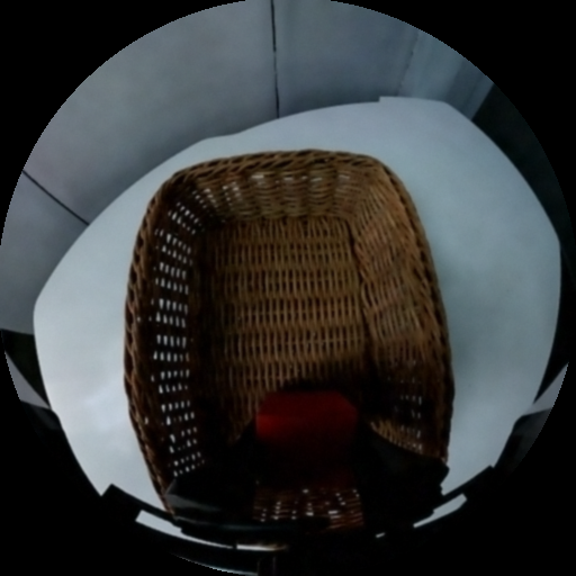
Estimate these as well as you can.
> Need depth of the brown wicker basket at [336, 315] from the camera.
Approximately 149 millimeters.
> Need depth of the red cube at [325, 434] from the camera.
Approximately 77 millimeters.
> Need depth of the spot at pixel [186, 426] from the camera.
Approximately 105 millimeters.
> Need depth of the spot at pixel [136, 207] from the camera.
Approximately 197 millimeters.
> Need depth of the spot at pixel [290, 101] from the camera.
Approximately 258 millimeters.
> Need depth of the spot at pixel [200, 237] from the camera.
Approximately 161 millimeters.
